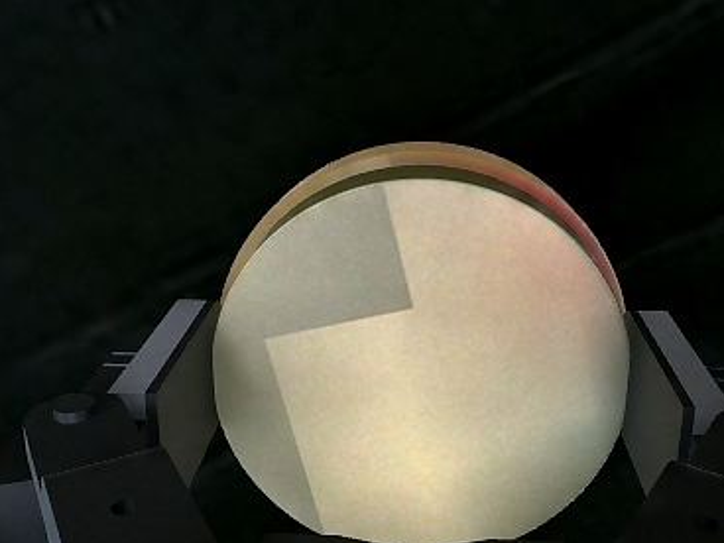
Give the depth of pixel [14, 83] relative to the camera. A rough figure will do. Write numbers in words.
seventeen centimetres
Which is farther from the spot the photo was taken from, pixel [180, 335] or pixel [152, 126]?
pixel [152, 126]
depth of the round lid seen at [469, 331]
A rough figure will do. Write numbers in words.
fourteen centimetres
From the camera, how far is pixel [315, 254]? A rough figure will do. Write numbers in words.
fourteen centimetres
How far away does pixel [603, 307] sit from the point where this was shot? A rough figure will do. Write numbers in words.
fourteen centimetres
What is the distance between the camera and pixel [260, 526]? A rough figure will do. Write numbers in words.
twenty centimetres
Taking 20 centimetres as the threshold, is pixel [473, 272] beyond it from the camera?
no
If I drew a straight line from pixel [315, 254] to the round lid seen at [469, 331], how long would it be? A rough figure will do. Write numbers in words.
three centimetres
